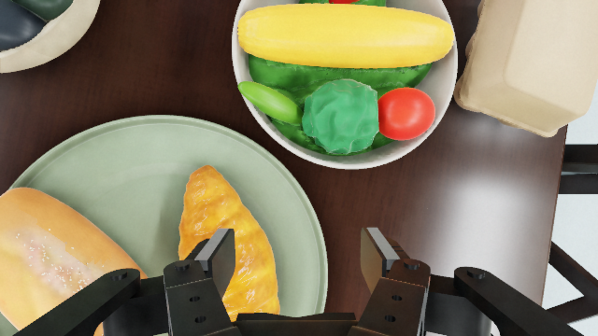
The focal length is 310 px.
**What's the camera depth reading for the white bowl seen at 445,69 in cm?**
about 24.6cm

**Estimate the camera's range to the toy broccoli seen at 332,105. Answer in cm.**
about 20.9cm

**How far back from the lens is the yellow toy food seen at 389,36 in cm?**
about 21.5cm

**Any idea how far the white bowl seen at 445,69 is from the toy broccoli seen at 332,105 in cm?**
about 10.6cm

